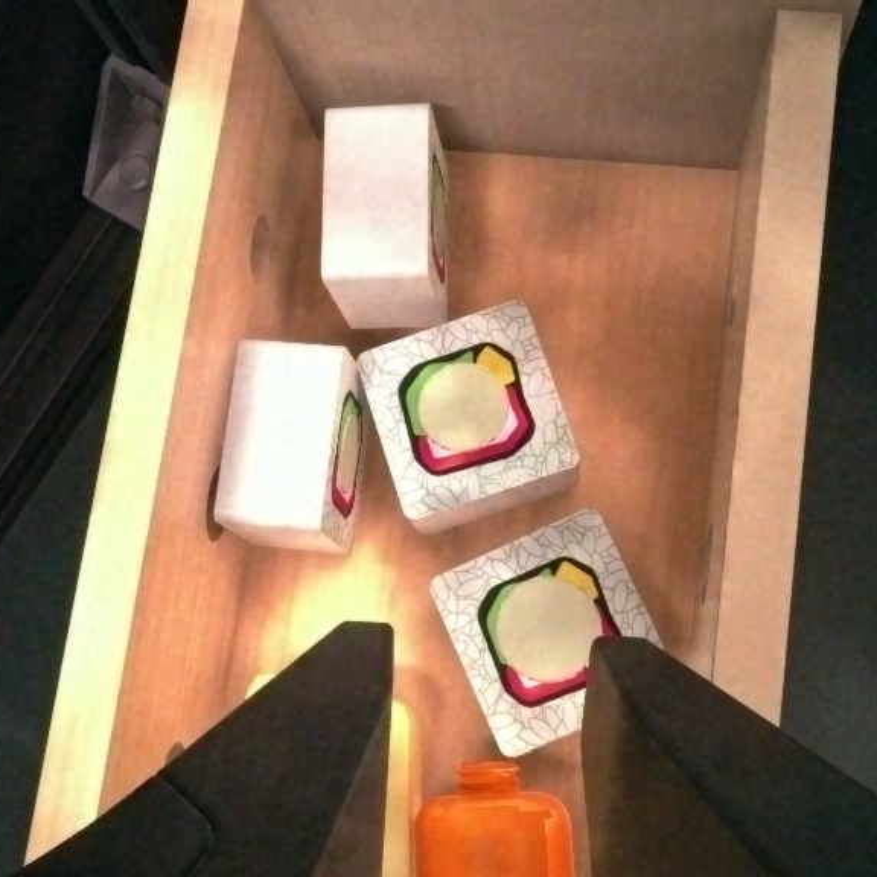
Operator: is it lined up with the white patterned block at [527, 626] within 0.028 metres or not
Answer in JSON.
Robot: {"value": false}
Operator: Determine whether the gripper is lined up with the white block at [288, 439] to a tolerance of 0.02 metres. Answer in JSON.
Robot: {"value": false}
Operator: Give me the fingertip distance to the point at [188, 643]. Report lengths in metres. Answer in JSON.
Robot: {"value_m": 0.158}
Operator: Along the approach vector, what's the offset from the TCP to the white block at [288, 439] (metres)? Answer in JSON.
Robot: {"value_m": 0.151}
Operator: How far do the fingertips need to slide left or right to match up with the point at [38, 268] (metres)? Answer in JSON. Positive means right.
Robot: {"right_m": -0.096}
Operator: Is the white patterned block at [527, 626] beyond where the jaws end up after a 0.24 metres advance along their pointing direction? Answer in JSON.
Robot: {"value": false}
